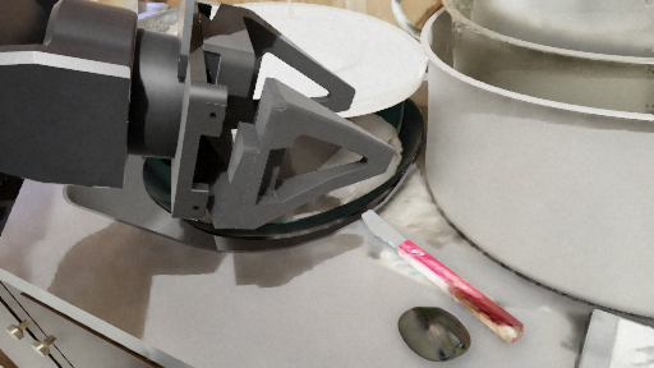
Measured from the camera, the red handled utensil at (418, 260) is 35.7 cm away.
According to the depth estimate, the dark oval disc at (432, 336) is 30.3 cm from the camera.
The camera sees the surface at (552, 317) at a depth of 31.4 cm.
